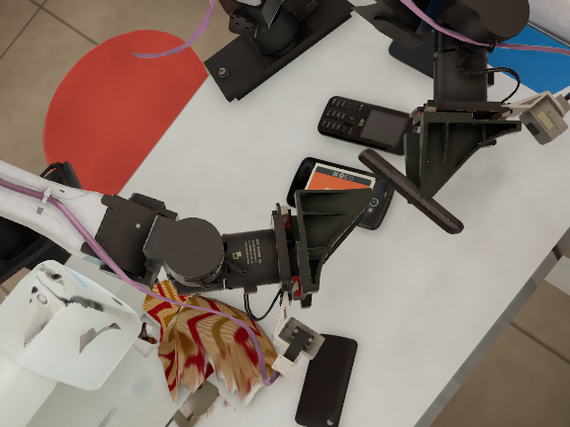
(1) Which lies at the greater depth: the black back cover at (368, 157) or the black keypad phone at (365, 121)?
Solution: The black keypad phone
(2) For this photo, is the surface at (417, 197) or the surface at (157, 291) closer to the camera?
Solution: The surface at (417, 197)
(3) what depth is the surface at (415, 130) at
Solution: 46.7 inches
(4) I want to know how far the surface at (1, 225) is from the camera.
Solution: 51.6 inches
(5) Which is nearer to the camera, would you say: the surface at (242, 356) or the surface at (415, 9)?
Solution: The surface at (415, 9)
(6) How far back from the lens is the surface at (327, 15)?
Solution: 50.7 inches
(7) Measure the black keypad phone at (365, 121) to the black back cover at (368, 157), straight line.
Solution: 6.8 inches
